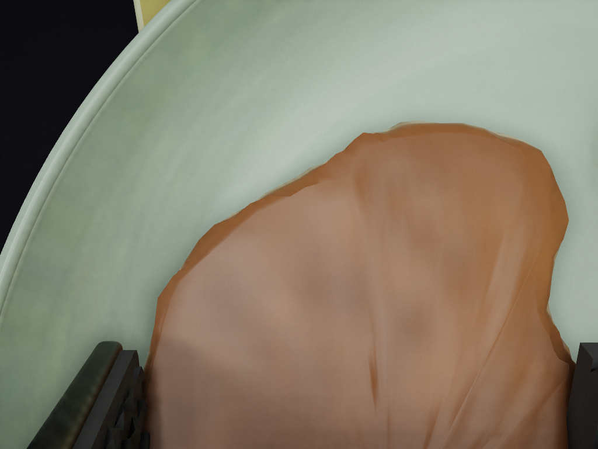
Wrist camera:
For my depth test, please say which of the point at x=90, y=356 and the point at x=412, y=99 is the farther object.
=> the point at x=412, y=99
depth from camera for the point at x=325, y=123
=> 12.2 cm
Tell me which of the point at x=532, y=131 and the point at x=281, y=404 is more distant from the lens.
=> the point at x=532, y=131
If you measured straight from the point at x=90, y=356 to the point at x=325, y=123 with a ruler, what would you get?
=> 6.4 cm
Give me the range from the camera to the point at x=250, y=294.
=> 9.2 cm
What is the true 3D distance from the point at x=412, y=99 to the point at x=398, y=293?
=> 4.7 cm
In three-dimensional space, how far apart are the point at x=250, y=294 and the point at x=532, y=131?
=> 6.6 cm
